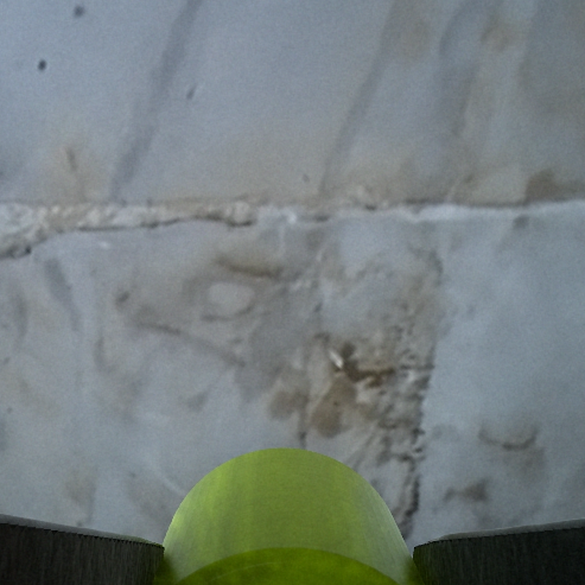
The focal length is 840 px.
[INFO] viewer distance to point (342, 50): 15.9 cm.
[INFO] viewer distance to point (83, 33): 15.6 cm.
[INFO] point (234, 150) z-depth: 15.9 cm.
